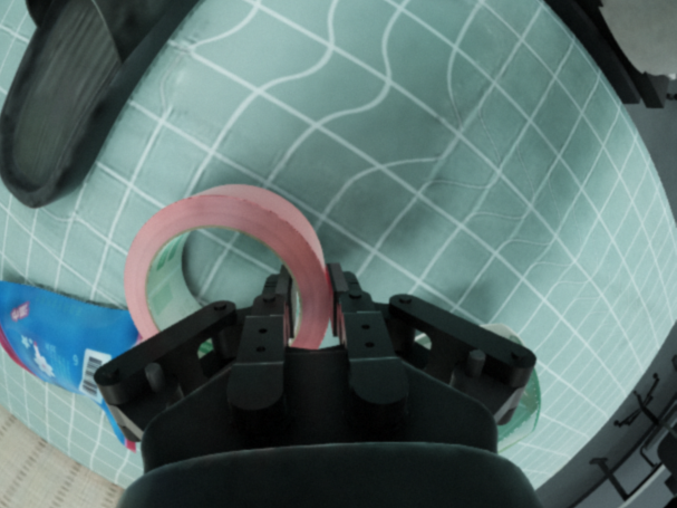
The distance between the camera and the black slipper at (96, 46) comes out to 12.4 centimetres.
Pointing the fingers straight at the black slipper calls for a shift of 13.1 centimetres left and 14.5 centimetres up.
